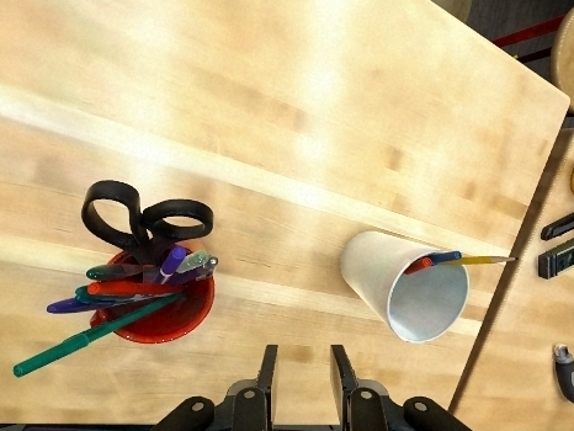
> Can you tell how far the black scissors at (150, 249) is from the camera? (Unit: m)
0.20
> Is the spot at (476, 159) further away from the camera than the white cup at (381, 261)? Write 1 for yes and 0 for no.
1
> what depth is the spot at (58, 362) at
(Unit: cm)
30
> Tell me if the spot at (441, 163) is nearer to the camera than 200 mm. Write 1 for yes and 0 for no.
0
